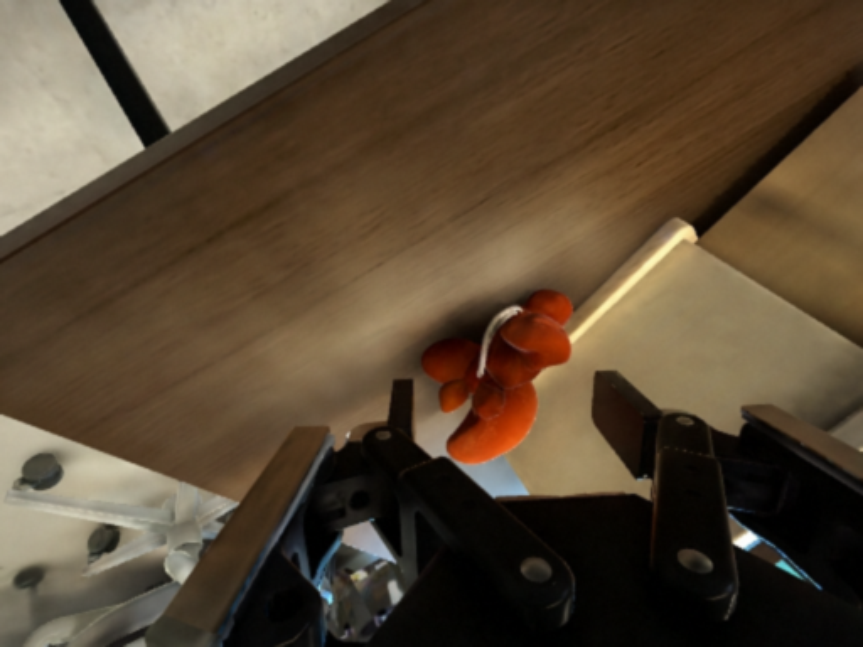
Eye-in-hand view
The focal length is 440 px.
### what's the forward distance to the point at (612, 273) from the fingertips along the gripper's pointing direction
about 5.3 centimeters

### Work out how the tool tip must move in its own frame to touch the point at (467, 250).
left: 1.3 centimeters, up: 5.3 centimeters, forward: 0.8 centimeters

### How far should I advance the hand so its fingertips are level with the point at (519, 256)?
about 2.2 centimeters

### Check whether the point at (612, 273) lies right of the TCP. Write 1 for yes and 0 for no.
1

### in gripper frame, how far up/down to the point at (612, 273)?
up: 3.6 centimeters

